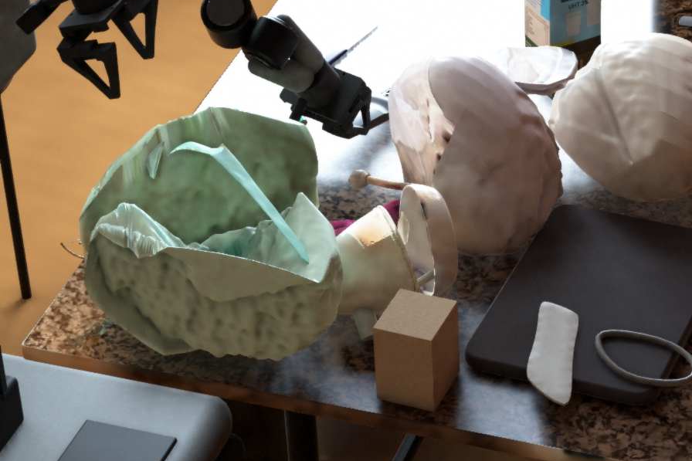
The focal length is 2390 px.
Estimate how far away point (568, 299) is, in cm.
278.3
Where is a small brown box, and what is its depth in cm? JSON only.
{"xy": [404, 332], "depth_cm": 261.3}
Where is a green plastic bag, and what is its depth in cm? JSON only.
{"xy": [254, 279], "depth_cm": 260.5}
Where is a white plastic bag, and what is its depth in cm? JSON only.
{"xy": [484, 176], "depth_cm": 283.0}
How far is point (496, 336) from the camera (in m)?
2.731
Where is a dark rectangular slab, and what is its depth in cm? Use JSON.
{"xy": [623, 336], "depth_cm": 271.7}
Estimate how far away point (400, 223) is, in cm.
280.2
